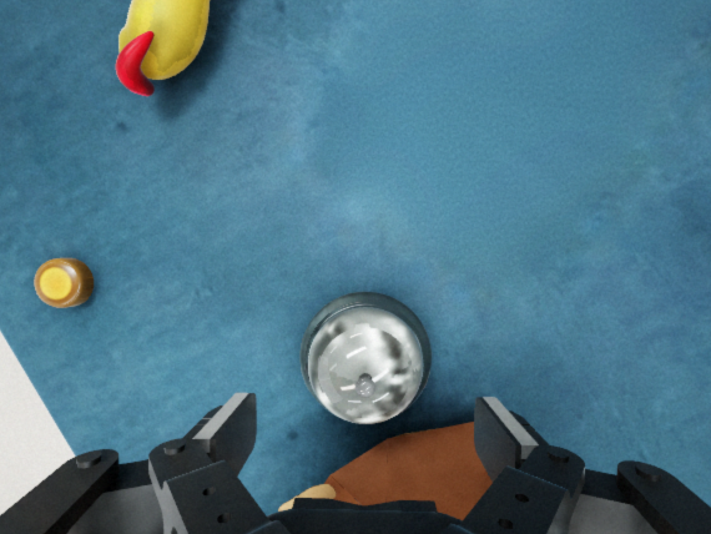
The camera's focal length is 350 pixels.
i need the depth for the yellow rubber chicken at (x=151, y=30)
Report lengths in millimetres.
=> 183 millimetres
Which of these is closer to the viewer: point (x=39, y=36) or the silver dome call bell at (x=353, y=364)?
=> the silver dome call bell at (x=353, y=364)
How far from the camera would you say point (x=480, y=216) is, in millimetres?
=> 214 millimetres
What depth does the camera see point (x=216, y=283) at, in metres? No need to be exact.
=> 0.22 metres
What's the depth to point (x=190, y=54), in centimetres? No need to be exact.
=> 20 centimetres
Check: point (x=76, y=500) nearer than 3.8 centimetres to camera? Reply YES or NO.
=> NO
